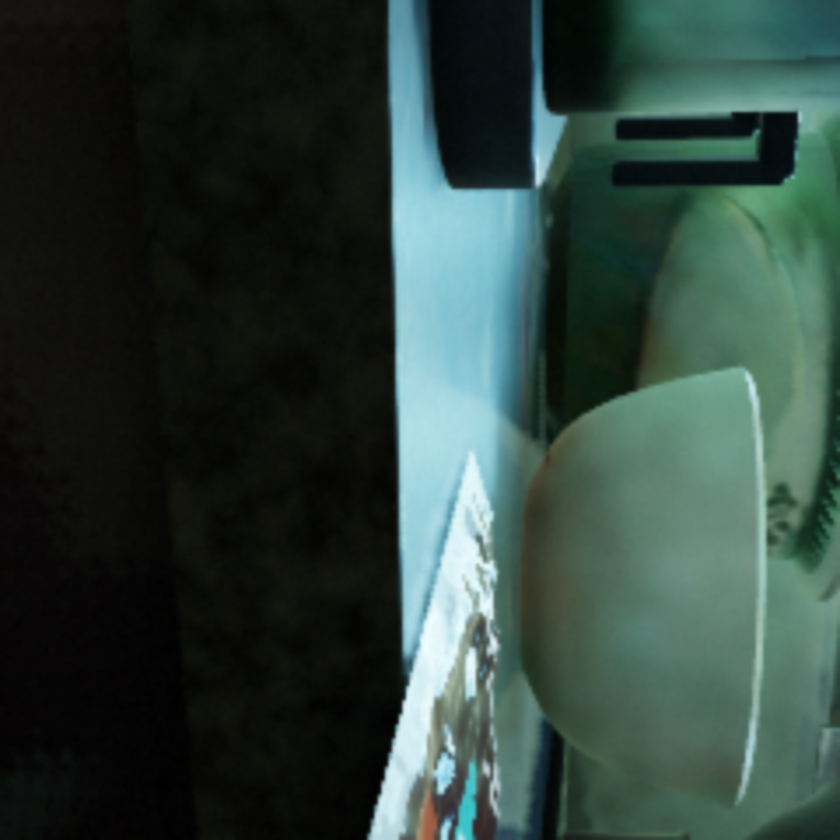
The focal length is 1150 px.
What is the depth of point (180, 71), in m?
0.164
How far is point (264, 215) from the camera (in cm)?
16.8
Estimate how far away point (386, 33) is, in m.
0.159
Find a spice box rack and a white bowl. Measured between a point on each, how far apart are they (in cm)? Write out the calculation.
Spice box rack: pixel (484, 5), depth ≈ 18.1 cm
White bowl: pixel (610, 666), depth ≈ 37.1 cm
Gap in the image plane ≈ 14.1 cm
Depth gap = 37.1 - 18.1 = 19.0 cm
Straight-line distance = sqrt(gap in the image plane^2 + depth gap^2) = sqrt(14.1^2 + 19.0^2) = 23.7 cm
